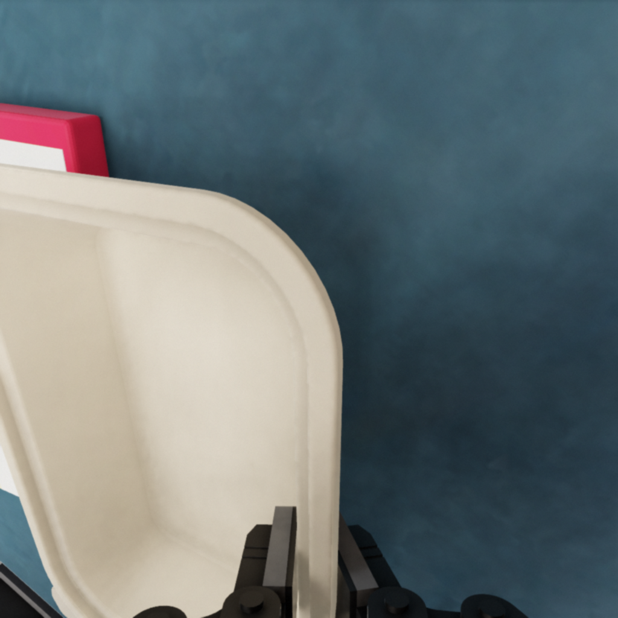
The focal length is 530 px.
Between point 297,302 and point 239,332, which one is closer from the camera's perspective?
point 297,302

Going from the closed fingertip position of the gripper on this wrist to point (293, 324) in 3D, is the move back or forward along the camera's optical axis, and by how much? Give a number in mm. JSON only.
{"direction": "back", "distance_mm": 46}

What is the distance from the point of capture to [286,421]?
16.4cm

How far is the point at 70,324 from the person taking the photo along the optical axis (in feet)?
0.574

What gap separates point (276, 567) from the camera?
0.123 m

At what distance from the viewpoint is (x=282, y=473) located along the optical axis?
0.175m

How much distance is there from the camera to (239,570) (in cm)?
12.9

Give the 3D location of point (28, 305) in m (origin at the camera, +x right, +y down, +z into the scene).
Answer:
(-0.087, -0.001, 0.164)

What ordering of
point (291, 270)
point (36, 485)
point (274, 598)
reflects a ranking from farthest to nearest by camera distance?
point (36, 485), point (274, 598), point (291, 270)

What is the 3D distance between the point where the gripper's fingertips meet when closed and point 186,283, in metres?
0.085

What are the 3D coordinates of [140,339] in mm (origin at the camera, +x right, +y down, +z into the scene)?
(-58, 11, 184)

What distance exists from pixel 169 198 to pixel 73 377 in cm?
10.9

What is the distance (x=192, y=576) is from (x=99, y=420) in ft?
0.244

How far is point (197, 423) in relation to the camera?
0.615 feet

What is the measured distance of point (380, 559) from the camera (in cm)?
13.3

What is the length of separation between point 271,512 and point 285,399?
0.170ft

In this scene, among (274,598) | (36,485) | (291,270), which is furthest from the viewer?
(36,485)

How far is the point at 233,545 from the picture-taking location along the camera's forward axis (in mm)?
208

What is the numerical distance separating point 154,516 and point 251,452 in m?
0.077

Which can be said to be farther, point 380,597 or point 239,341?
point 239,341

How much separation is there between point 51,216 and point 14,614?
1.435 feet

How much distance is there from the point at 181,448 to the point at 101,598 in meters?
0.073

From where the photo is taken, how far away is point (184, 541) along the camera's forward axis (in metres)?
0.222

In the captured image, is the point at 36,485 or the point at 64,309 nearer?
the point at 64,309

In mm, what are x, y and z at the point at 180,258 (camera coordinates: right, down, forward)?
(-38, -15, 159)

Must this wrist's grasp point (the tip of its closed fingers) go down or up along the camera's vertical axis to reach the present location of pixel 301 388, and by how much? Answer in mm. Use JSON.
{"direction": "up", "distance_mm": 51}

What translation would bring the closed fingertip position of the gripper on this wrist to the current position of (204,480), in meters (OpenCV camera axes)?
(-0.040, -0.003, 0.051)
